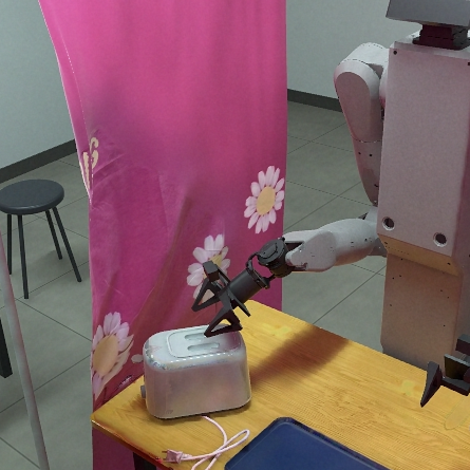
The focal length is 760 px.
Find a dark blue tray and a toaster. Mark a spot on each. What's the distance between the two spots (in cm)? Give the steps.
Dark blue tray: at (296, 449), depth ≈ 159.0 cm
Toaster: at (179, 390), depth ≈ 164.1 cm
Gap in the image plane ≈ 27.2 cm
Depth gap = 164.1 - 159.0 = 5.1 cm
Straight-line distance = sqrt(gap in the image plane^2 + depth gap^2) = sqrt(27.2^2 + 5.1^2) = 27.7 cm
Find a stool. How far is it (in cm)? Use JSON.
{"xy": [24, 201], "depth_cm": 340.5}
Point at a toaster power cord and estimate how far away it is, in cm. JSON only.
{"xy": [218, 454], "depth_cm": 158.5}
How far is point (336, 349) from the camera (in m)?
1.882
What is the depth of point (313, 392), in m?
1.747
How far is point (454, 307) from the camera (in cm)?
168.9
